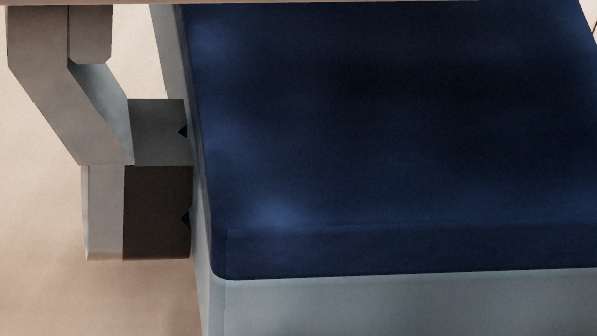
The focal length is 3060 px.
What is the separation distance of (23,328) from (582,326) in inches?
3.92

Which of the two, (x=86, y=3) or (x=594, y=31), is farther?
(x=594, y=31)

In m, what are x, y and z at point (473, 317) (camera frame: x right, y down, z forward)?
(0.023, 0.020, 0.407)

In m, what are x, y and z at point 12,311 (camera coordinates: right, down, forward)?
(-0.044, 0.022, 0.473)

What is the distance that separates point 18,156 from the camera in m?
0.510

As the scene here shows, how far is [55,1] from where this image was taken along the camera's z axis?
394mm

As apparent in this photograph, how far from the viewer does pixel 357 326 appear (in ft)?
1.329

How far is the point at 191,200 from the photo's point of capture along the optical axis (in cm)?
42.3

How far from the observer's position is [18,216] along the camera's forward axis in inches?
19.49

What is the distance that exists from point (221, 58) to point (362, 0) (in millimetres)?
36

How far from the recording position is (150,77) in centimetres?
53.3

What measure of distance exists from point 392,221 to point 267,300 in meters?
0.020

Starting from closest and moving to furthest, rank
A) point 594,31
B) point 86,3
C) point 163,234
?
point 86,3, point 163,234, point 594,31

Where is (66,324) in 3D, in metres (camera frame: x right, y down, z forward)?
(-0.036, 0.024, 0.470)

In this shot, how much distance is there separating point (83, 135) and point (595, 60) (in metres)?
0.075

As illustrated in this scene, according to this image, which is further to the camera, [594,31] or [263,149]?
[594,31]

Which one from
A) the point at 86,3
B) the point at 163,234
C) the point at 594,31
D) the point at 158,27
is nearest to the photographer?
the point at 86,3

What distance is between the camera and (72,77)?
0.409 metres

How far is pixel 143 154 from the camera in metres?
0.422

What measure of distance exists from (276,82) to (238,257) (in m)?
0.037

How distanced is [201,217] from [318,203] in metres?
0.023

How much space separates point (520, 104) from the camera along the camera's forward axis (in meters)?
0.423
